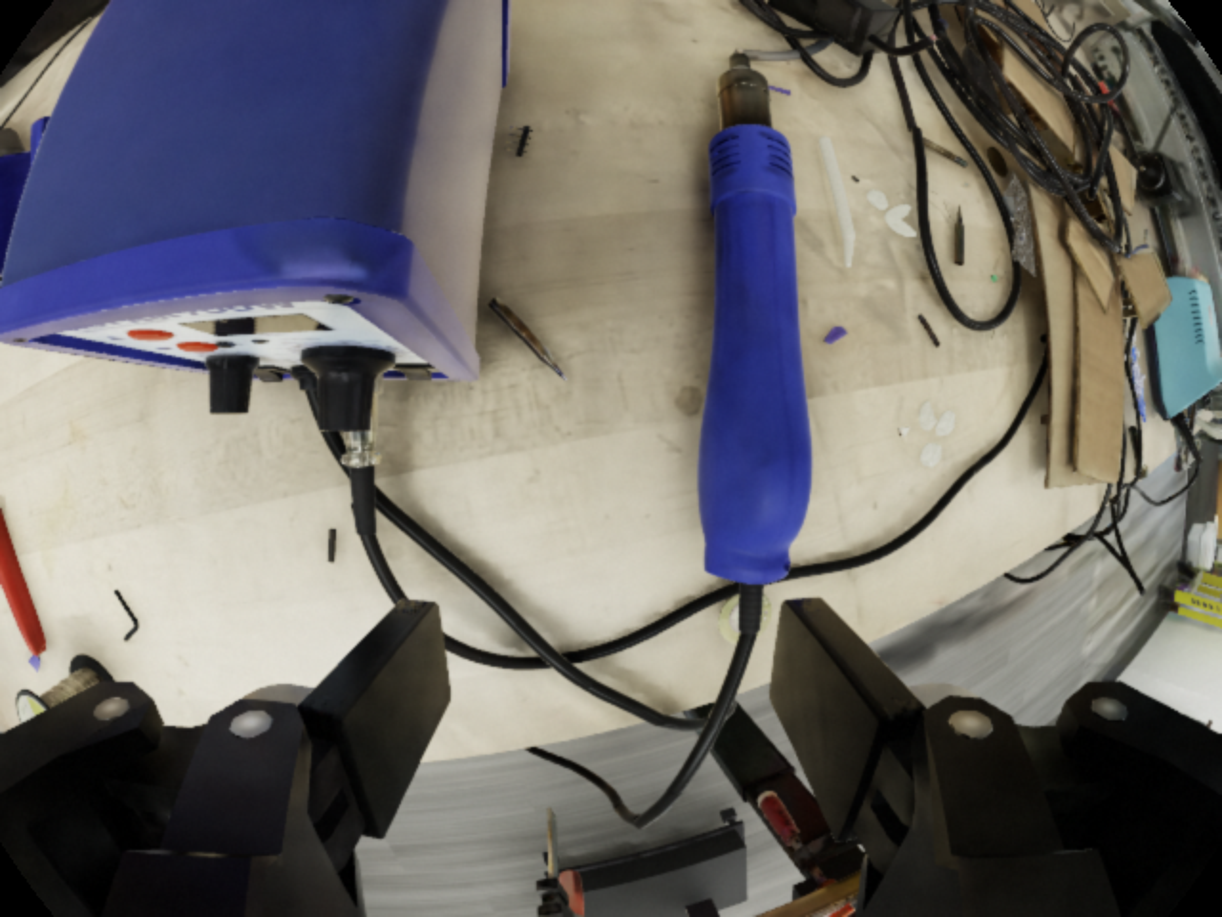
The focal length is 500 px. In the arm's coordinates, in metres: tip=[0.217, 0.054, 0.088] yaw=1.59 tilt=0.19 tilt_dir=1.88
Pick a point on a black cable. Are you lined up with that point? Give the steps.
Black cable: at (506, 610)
Where the gripper would land: (559, 524)
Error right in the image ≈ -0.023 m
Error up in the image ≈ -0.032 m
Image right, in the arm's axes = (cos(yaw), sin(yaw)) = (cos(1.59), sin(1.59)) = (-0.019, 1.000)
Image up, in the arm's axes = (-sin(yaw), cos(yaw)) = (-1.000, -0.019)
Move = error right × image right + error up × image up = -0.023 × (-0.019, 1.000) + (-0.032) × (-1.000, -0.019) = (0.032, -0.022) m
Goal = tip + move = (0.217, 0.054) + (0.032, -0.022) = (0.249, 0.032) m
Length of the move = √(0.032² + (-0.022)²) = 0.039 m
Lined up (within 0.02 m)? 0.039 ≥ 0.02, so no
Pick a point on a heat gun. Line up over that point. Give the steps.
Heat gun: at (753, 283)
Where the gripper would land: (559, 524)
Error right in the image ≈ 0.067 m
Error up in the image ≈ 0.092 m
Image right, in the arm's axes = (cos(yaw), sin(yaw)) = (cos(1.59), sin(1.59)) = (-0.019, 1.000)
Image up, in the arm's axes = (-sin(yaw), cos(yaw)) = (-1.000, -0.019)
Move = error right × image right + error up × image up = 0.067 × (-0.019, 1.000) + 0.092 × (-1.000, -0.019) = (-0.093, 0.065) m
Goal = tip + move = (0.217, 0.054) + (-0.093, 0.065) = (0.124, 0.119) m
Length of the move = √((-0.093)² + 0.065²) = 0.113 m
Lined up to begin with (within 0.02 m)? 0.113 ≥ 0.02, so no
